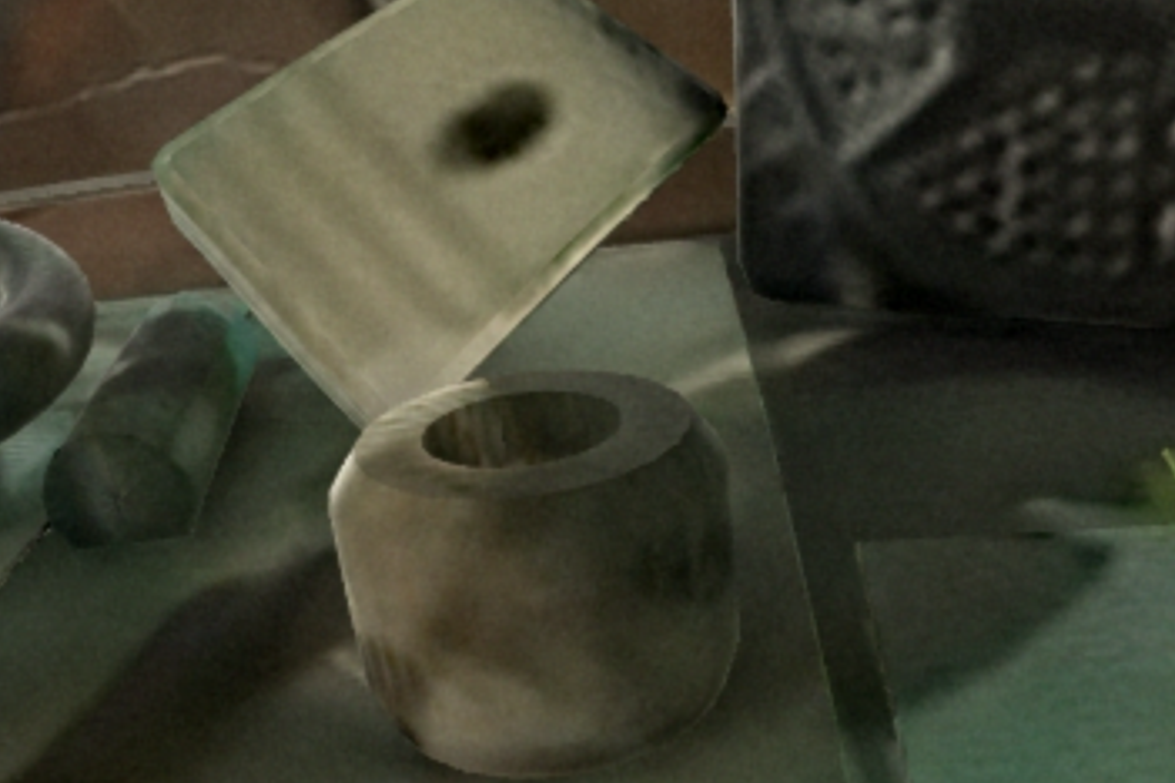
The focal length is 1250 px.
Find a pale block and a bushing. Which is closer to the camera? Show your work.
Pale block: at (527, 168), depth ≈ 10.1 cm
Bushing: at (480, 500), depth ≈ 6.4 cm
Depths: 6.4 < 10.1
Answer: bushing
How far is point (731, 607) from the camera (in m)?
0.07
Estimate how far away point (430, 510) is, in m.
0.06
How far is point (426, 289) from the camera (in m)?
0.10
